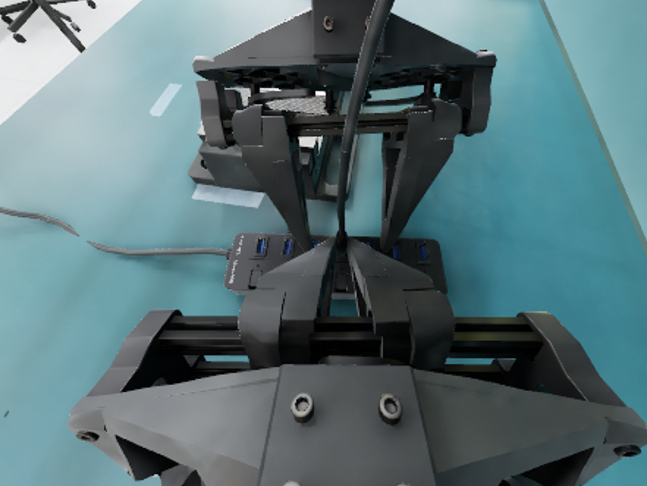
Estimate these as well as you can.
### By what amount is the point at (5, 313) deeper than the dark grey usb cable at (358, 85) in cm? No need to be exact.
It's 15 centimeters deeper.

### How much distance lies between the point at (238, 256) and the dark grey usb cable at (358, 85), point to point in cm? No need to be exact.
It comes to 15 centimeters.

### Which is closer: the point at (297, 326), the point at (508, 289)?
The nearer one is the point at (297, 326).

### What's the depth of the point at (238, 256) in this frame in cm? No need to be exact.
18 centimeters.

